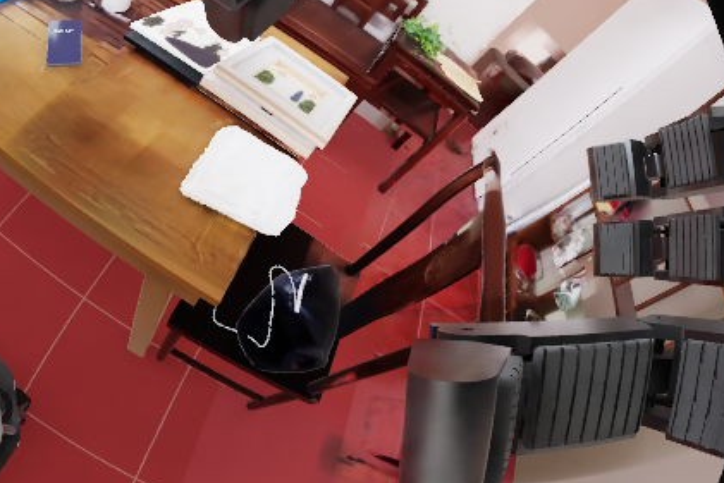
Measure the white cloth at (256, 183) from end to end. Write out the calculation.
Real size ≈ 18.9 cm
Endpoints: (201, 156), (297, 203)
Apparent size = √((297 - 201)² + (203 - 156)²) = 107 px
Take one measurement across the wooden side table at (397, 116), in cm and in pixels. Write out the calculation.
Real size ≈ 39.9 cm
Endpoints: (369, 89), (431, 149)
Apparent size = √((431 - 369)² + (149 - 89)²) = 86 px
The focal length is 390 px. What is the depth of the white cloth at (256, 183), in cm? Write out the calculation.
Depth = focal length × real size / apparent size = 390 × 18.9 / 107 = 68.9 cm
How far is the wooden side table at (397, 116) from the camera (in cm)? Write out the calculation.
Depth = focal length × real size / apparent size = 390 × 39.9 / 86 = 180.9 cm
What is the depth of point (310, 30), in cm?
152.9
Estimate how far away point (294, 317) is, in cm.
76.7
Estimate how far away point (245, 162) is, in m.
0.66
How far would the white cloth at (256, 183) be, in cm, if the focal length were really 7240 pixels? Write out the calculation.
Depth = focal length × real size / apparent size = 7240 × 18.9 / 107 = 1278.8 cm
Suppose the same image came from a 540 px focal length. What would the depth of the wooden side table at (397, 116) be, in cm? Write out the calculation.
Depth = focal length × real size / apparent size = 540 × 39.9 / 86 = 250.5 cm
